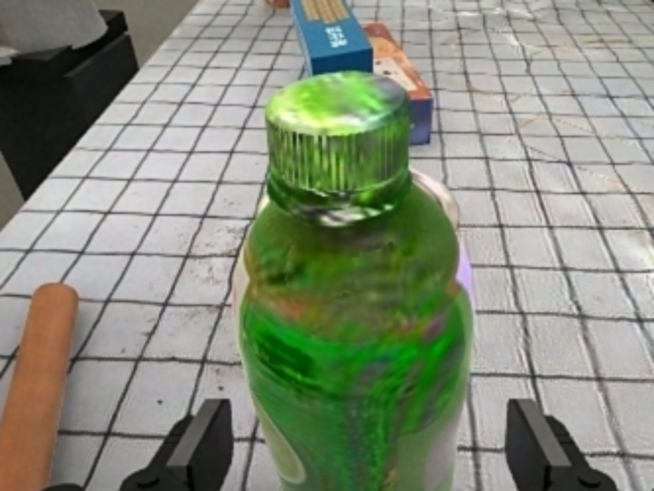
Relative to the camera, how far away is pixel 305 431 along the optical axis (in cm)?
14.3

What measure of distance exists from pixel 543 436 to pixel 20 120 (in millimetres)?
757

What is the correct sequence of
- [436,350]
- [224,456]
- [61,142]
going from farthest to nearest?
[61,142] > [224,456] > [436,350]

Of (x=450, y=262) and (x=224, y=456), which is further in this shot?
(x=224, y=456)

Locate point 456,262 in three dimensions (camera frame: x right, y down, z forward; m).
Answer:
(0.031, 0.004, 0.132)

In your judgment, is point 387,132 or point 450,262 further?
point 450,262

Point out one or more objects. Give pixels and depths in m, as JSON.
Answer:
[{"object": "blue cookie box", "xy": [315, 30], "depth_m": 0.494}]

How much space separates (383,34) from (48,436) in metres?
0.499

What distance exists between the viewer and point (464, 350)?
0.453 ft

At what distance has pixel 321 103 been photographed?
115mm

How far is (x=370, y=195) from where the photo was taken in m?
0.115

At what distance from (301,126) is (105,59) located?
0.710 metres

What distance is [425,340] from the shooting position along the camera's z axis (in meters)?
0.125

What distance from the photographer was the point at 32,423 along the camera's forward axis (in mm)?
284

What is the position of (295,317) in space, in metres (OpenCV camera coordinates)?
(-0.007, 0.016, 0.124)

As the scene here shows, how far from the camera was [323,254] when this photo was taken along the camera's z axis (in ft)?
0.400

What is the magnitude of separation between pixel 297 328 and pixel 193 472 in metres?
0.047

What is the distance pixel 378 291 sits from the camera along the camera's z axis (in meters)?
0.120
